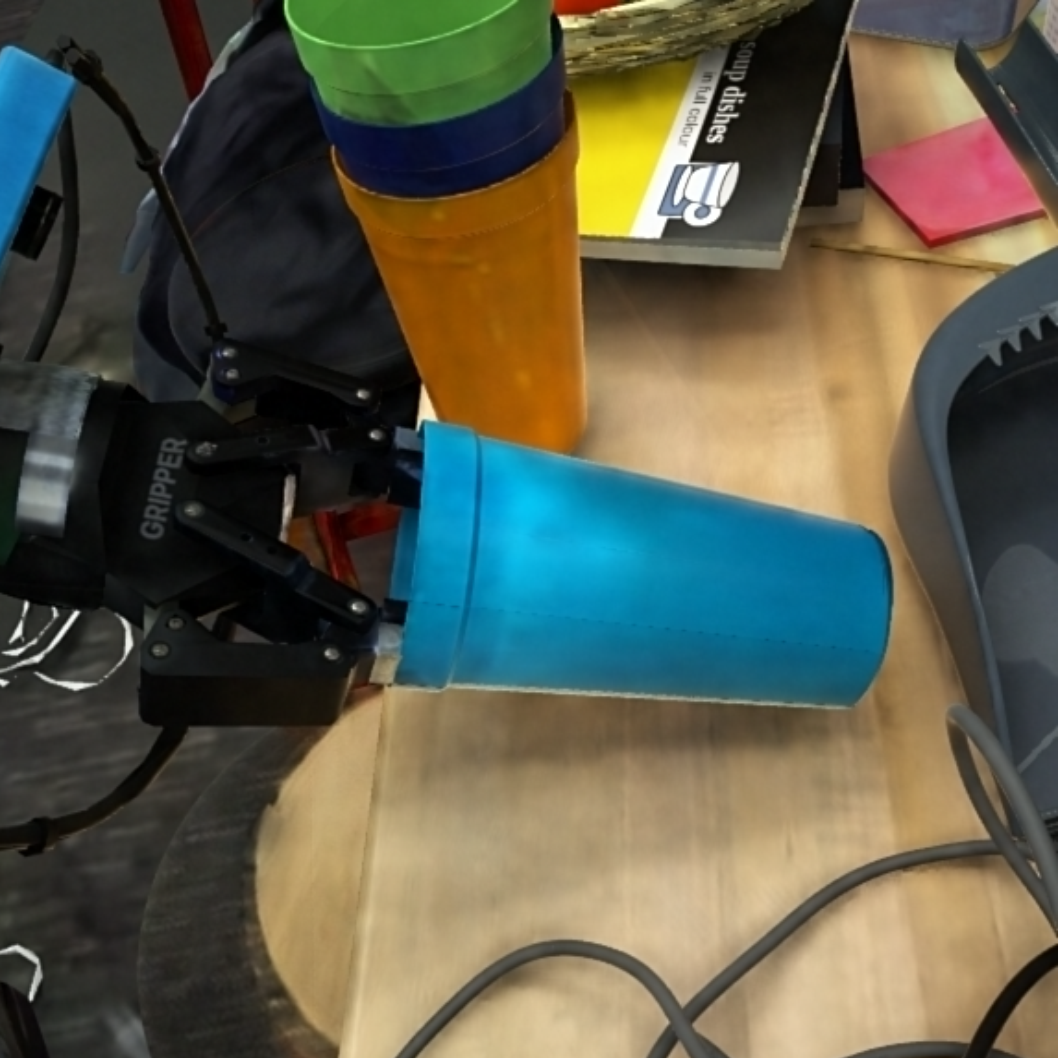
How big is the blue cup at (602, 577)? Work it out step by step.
Physical size ≈ 16.8 cm
Opposite edges: (395, 552), (891, 614)
Size in the image = √((891 - 395)² + (614 - 552)²) = 500 px
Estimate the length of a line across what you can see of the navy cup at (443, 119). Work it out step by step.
Physical size ≈ 7.9 cm
Opposite edges: (336, 148), (564, 87)
Size in the image = √((564 - 336)² + (148 - 87)²) = 236 px
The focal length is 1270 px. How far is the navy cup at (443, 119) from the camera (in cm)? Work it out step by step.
Distance from the camera = focal length · physical size / size in the image = 1270 · 7.9 / 236 = 42.5 cm
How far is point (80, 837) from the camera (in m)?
1.633
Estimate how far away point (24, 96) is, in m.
0.351
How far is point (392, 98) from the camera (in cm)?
40.2
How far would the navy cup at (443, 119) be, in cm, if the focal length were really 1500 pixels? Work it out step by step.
Distance from the camera = focal length · physical size / size in the image = 1500 · 7.9 / 236 = 50.2 cm
